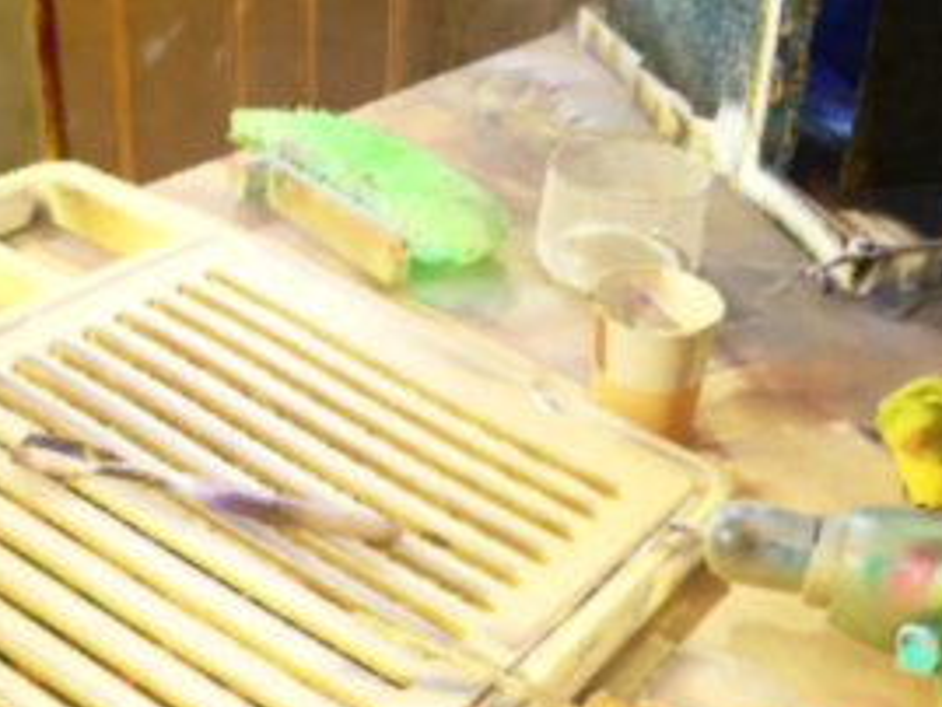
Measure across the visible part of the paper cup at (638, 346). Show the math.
Physical size ≈ 6.5 cm
Endpoints: (591, 332), (707, 366)
Apparent size = √((707 − 591)² + (366 − 332)²) = 121 px
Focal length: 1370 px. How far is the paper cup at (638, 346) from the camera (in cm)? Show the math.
Distance = focal length × physical size ÷ apparent size = 1370 × 6.5 ÷ 121 = 73.6 cm
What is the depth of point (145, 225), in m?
0.858
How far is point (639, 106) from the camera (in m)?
1.218
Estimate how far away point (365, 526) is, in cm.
61.1
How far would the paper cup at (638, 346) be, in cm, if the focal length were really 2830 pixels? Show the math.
Distance = focal length × physical size ÷ apparent size = 2830 × 6.5 ÷ 121 = 152.0 cm
